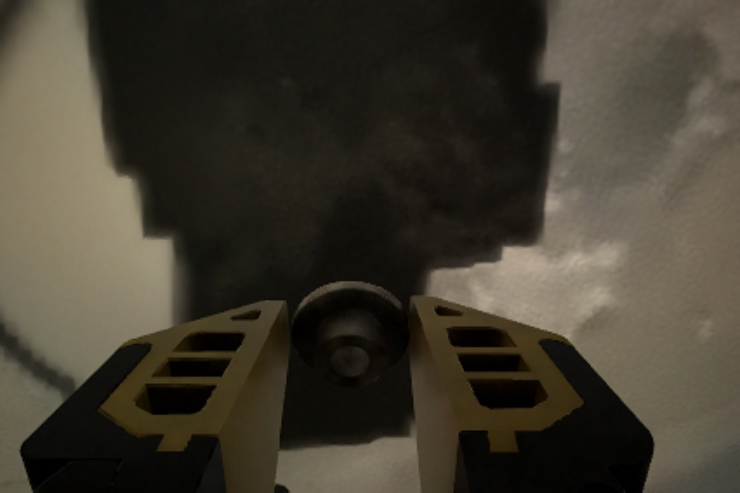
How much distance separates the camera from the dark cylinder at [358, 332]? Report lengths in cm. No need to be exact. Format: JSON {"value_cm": 15}
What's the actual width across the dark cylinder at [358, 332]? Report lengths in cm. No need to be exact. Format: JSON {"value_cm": 2}
